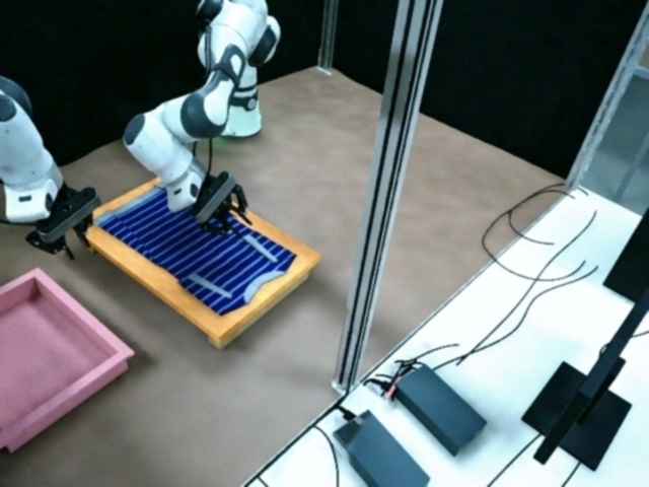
Q: Find the depth of the power supply at pixel <397, 469>.
A: 108.2 centimeters
Q: the surface at <397, 355> further than 90 centimeters from cam
(Y/N)
A: Y
Q: For this photo, is the board at pixel <149, 278> or the surface at <303, 72> closer to the camera?
A: the board at pixel <149, 278>
Q: Please report the distance between the lens and the surface at <210, 439>.
A: 113.3 centimeters
Q: Between the screen at pixel <571, 409> and the surface at <410, 97>, which is further from where the shot was taken?
A: the screen at pixel <571, 409>
Q: Which is more close to camera, the surface at <149, 102> or the surface at <378, 446>?
A: the surface at <378, 446>
